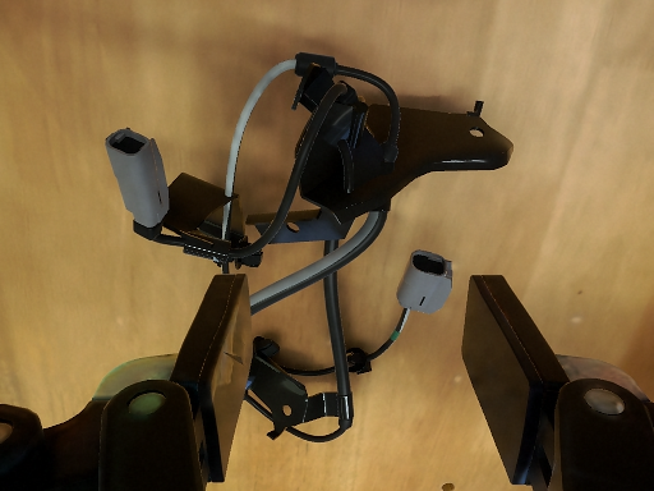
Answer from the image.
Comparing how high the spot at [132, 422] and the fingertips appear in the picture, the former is lower.
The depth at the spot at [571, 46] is 10.4 inches.
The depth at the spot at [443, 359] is 13.8 inches.
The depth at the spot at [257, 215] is 10.7 inches.
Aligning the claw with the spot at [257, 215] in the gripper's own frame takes 1.6 inches to the left and 1.4 inches down.
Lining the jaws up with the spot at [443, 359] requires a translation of 2.7 inches to the right and 5.9 inches down.
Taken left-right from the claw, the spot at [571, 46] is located 4.4 inches to the right.
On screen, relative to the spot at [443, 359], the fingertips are higher.
